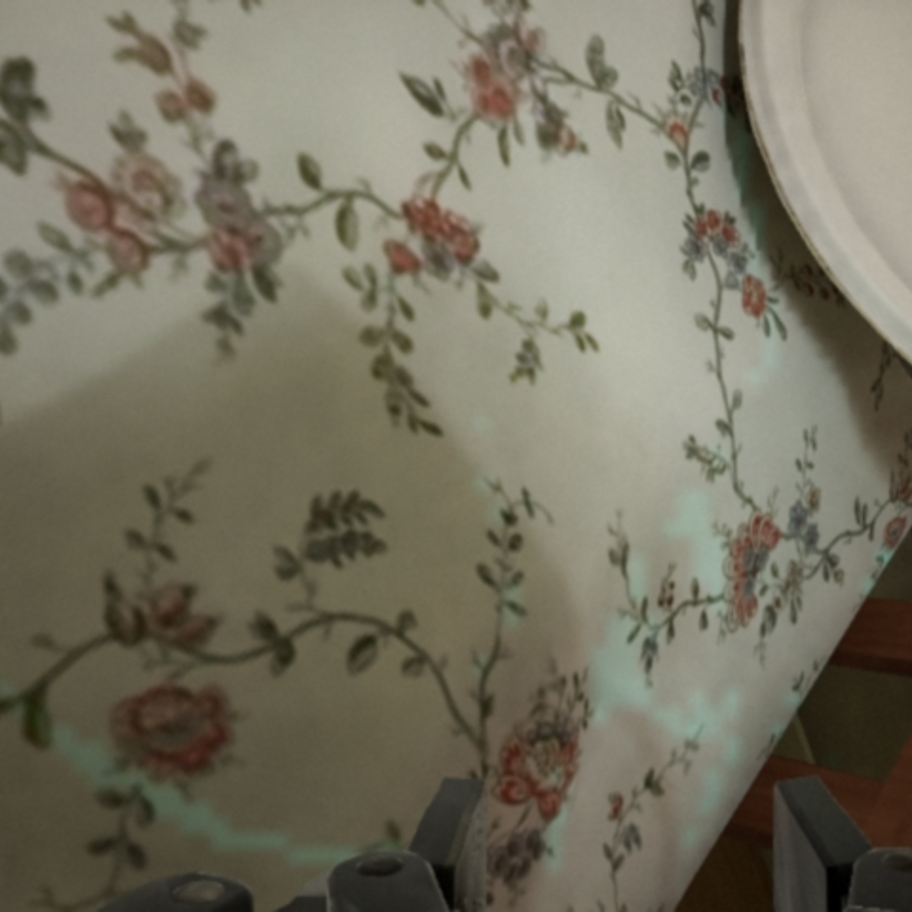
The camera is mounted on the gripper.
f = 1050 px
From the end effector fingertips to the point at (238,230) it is 16.1 cm.
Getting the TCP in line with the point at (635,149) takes 0.8 cm to the right and 15.8 cm up.
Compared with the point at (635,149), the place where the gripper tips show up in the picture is lower.
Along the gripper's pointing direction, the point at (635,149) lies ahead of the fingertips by 17.3 cm.
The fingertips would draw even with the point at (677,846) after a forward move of 19.4 cm.
